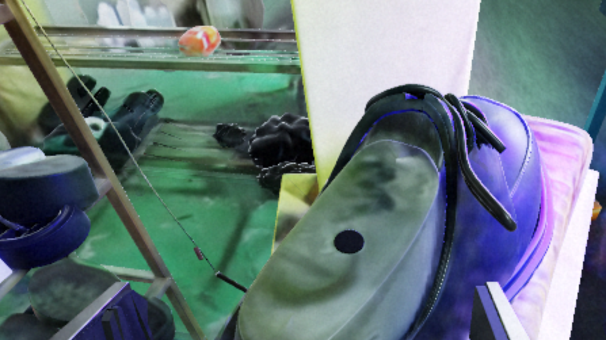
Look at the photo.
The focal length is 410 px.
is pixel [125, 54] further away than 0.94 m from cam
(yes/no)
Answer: yes
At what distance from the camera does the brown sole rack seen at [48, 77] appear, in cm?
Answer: 54.2 cm
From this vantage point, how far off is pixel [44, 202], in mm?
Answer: 497 mm
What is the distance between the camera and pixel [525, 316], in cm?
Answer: 20.2 cm
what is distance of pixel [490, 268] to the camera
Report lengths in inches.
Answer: 6.4 in
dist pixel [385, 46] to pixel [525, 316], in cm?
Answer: 29.8 cm
